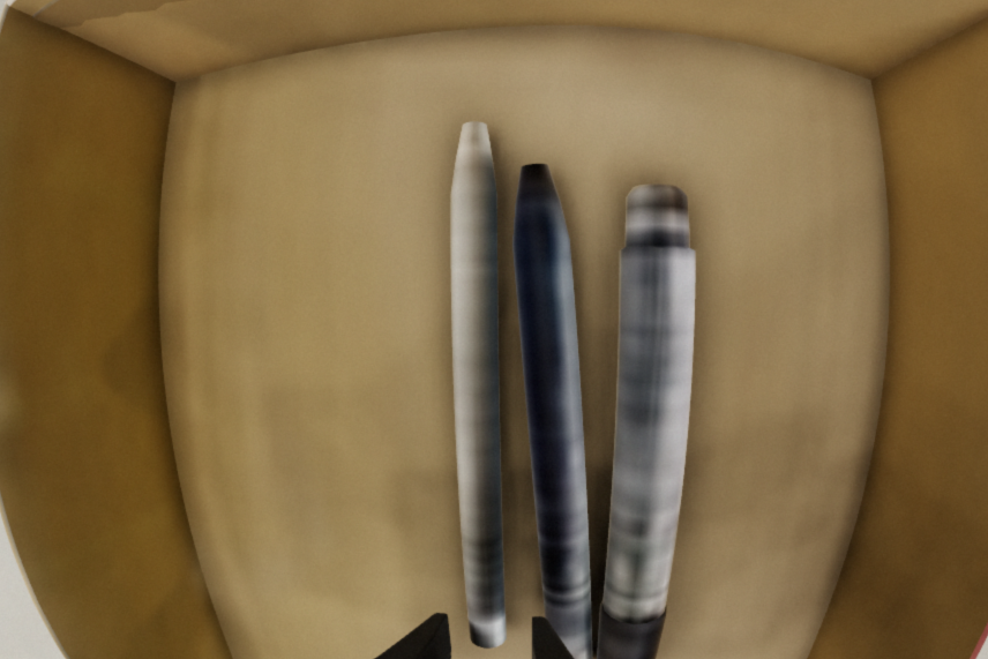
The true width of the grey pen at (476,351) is 10mm.
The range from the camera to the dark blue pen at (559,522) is 108mm.
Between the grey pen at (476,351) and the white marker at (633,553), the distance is 62mm.
